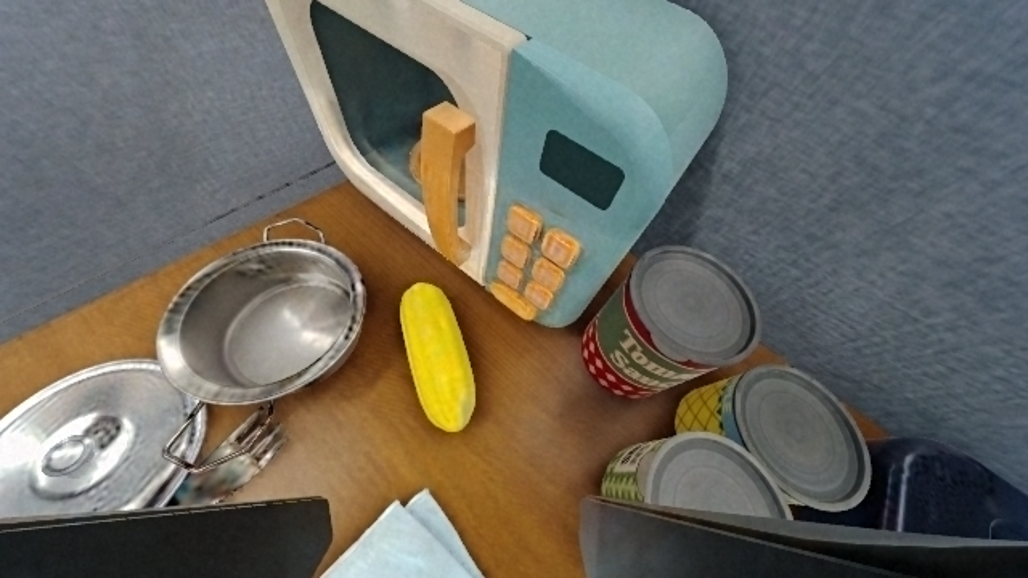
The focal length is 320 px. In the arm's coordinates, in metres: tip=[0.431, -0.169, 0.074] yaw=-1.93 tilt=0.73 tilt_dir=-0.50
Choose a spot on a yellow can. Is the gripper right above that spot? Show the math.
Yellow can: at (832, 442)
Spot straight below the gripper: (461, 490)
Gap right in the image ≈ 0.176 m
Gap up in the image ≈ 0.021 m
Image right, in the arm's axes = (cos(yaw), sin(yaw)) = (cos(-1.93), sin(-1.93)) = (-0.352, -0.936)
Image up, in the arm's axes = (-sin(yaw), cos(yaw)) = (0.936, -0.352)
Move = gap right · image right + gap up · image up = 0.176 · (-0.352, -0.936) + 0.021 · (0.936, -0.352) = (-0.042, -0.172) m
Goal = tip + move = (0.431, -0.169) + (-0.042, -0.172) = (0.389, -0.341) m
Distance to move = √((-0.042)² + (-0.172)²) = 0.177 m
Lined up (within 0.02 m)? 0.177 ≥ 0.02, so no
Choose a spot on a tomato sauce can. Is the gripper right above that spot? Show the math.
Tomato sauce can: at (688, 313)
Spot straight below the gripper: (461, 490)
Gap right in the image ≈ 0.100 m
Gap up in the image ≈ 0.073 m
Image right, in the arm's axes = (cos(yaw), sin(yaw)) = (cos(-1.93), sin(-1.93)) = (-0.352, -0.936)
Image up, in the arm's axes = (-sin(yaw), cos(yaw)) = (0.936, -0.352)
Move = gap right · image right + gap up · image up = 0.100 · (-0.352, -0.936) + 0.073 · (0.936, -0.352) = (0.033, -0.119) m
Goal = tip + move = (0.431, -0.169) + (0.033, -0.119) = (0.464, -0.288) m
Distance to move = √(0.033² + (-0.119)²) = 0.123 m
Lined up (within 0.02 m)? 0.123 ≥ 0.02, so no
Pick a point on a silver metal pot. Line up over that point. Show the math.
Silver metal pot: at (294, 289)
Spot straight below the gripper: (461, 490)
Gap right in the image ≈ -0.118 m
Gap up in the image ≈ 0.112 m
Image right, in the arm's axes = (cos(yaw), sin(yaw)) = (cos(-1.93), sin(-1.93)) = (-0.352, -0.936)
Image up, in the arm's axes = (-sin(yaw), cos(yaw)) = (0.936, -0.352)
Move = gap right · image right + gap up · image up = -0.118 · (-0.352, -0.936) + 0.112 · (0.936, -0.352) = (0.146, 0.071) m
Goal = tip + move = (0.431, -0.169) + (0.146, 0.071) = (0.577, -0.098) m
Distance to move = √(0.146² + 0.071²) = 0.162 m
Lined up to begin with (within 0.02 m)? 0.162 ≥ 0.02, so no
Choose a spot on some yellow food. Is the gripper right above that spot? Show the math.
Yellow food: at (428, 304)
Spot straight below the gripper: (461, 490)
Gap right in the image ≈ -0.028 m
Gap up in the image ≈ 0.094 m
Image right, in the arm's axes = (cos(yaw), sin(yaw)) = (cos(-1.93), sin(-1.93)) = (-0.352, -0.936)
Image up, in the arm's axes = (-sin(yaw), cos(yaw)) = (0.936, -0.352)
Move = gap right · image right + gap up · image up = -0.028 · (-0.352, -0.936) + 0.094 · (0.936, -0.352) = (0.098, -0.007) m
Goal = tip + move = (0.431, -0.169) + (0.098, -0.007) = (0.529, -0.176) m
Distance to move = √(0.098² + (-0.007)²) = 0.098 m
Lined up (within 0.02 m)? 0.098 ≥ 0.02, so no
